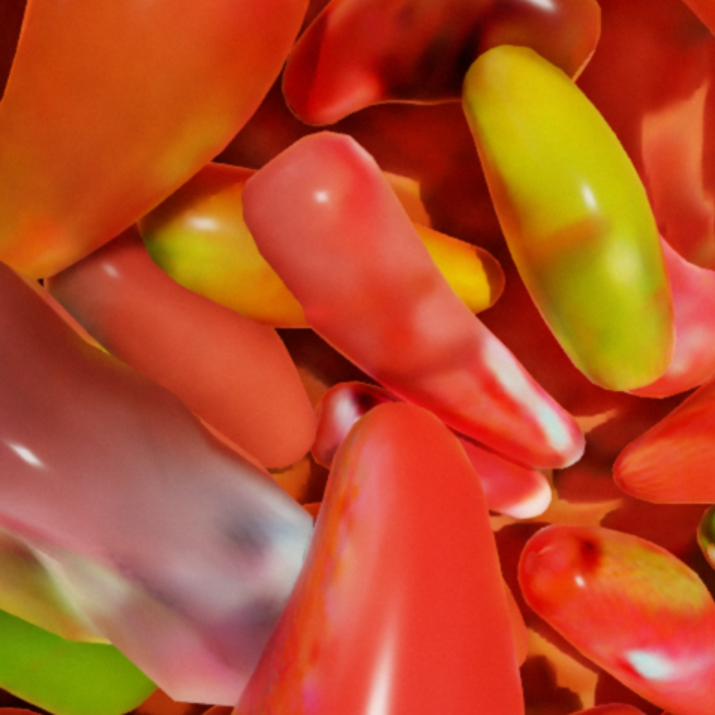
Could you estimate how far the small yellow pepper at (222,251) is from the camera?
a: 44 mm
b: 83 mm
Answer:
b: 83 mm
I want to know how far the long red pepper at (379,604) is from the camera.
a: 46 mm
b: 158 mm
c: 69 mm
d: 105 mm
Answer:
a: 46 mm
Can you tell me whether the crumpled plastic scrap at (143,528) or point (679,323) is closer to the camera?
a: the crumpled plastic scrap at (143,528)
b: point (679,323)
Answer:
a: the crumpled plastic scrap at (143,528)
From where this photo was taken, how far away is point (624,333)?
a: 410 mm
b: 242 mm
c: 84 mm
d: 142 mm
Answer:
c: 84 mm
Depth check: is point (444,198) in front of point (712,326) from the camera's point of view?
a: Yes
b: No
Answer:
b: No
